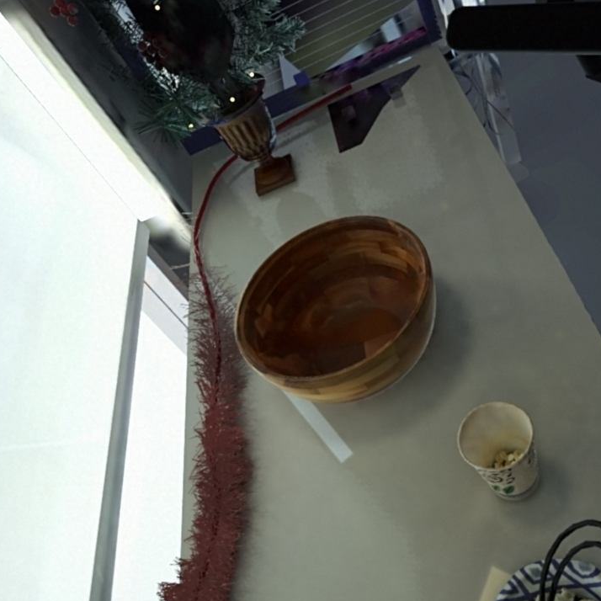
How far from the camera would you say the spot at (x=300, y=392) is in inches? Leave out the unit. 34.3
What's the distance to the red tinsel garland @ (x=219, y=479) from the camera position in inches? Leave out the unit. 36.9
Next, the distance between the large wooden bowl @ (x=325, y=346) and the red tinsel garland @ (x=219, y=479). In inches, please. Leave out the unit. 10.3
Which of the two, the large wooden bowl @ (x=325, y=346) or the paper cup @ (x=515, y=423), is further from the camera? large wooden bowl
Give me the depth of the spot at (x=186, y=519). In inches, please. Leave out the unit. 37.8
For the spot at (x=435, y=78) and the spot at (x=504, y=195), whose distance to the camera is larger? spot at (x=435, y=78)
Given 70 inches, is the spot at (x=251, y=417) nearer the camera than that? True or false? True.
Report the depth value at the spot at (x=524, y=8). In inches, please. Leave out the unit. 18.4
